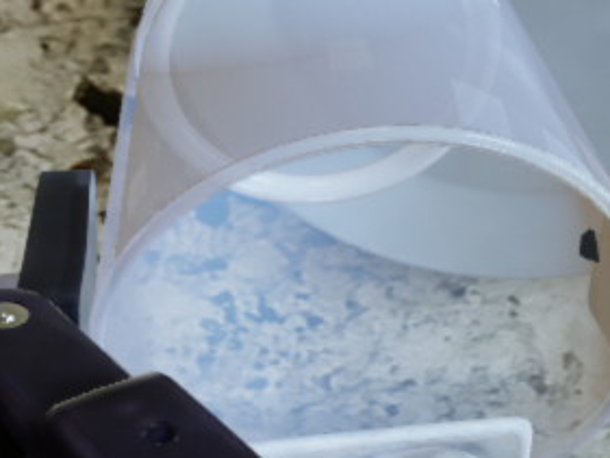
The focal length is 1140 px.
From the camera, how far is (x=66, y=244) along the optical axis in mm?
136

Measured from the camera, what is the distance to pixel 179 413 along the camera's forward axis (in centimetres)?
9.6

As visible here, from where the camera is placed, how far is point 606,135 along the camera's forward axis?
0.32m

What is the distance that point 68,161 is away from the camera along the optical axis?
0.32 metres

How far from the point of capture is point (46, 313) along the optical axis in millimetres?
117

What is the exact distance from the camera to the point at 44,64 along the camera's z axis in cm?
29.7

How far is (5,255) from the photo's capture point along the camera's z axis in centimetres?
33.9
